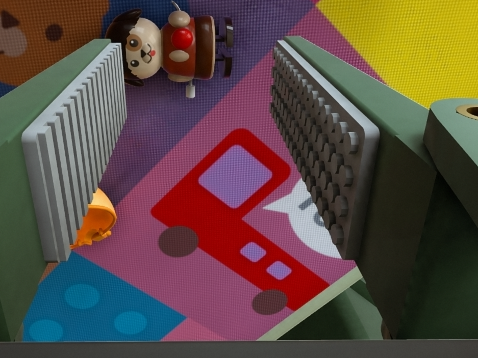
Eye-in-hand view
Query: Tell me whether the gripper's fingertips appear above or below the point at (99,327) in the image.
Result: Above.
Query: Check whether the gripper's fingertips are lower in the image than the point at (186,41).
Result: Yes.
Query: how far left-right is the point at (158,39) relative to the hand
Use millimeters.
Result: Left 17 mm.
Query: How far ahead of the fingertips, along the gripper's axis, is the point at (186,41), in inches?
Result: Approximately 2.9 in.
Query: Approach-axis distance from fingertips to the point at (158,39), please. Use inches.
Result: Approximately 3.1 in.
